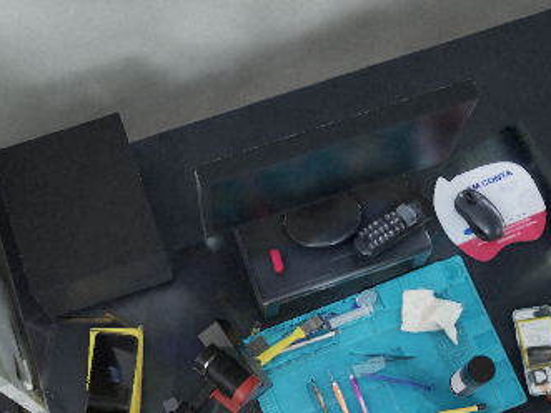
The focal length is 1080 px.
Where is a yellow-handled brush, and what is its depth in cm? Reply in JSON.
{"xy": [300, 328], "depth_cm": 203.2}
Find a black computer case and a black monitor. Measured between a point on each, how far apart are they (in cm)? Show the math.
Black computer case: at (100, 243), depth ≈ 190.4 cm
Black monitor: at (313, 213), depth ≈ 198.5 cm
Gap in the image plane ≈ 38.8 cm
Depth gap = 198.5 - 190.4 = 8.1 cm
Straight-line distance = √(gap in the image plane² + depth gap²) = √(38.8² + 8.1²) = 39.6 cm
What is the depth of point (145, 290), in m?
2.082
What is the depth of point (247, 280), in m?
2.080
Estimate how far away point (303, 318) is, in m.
2.046
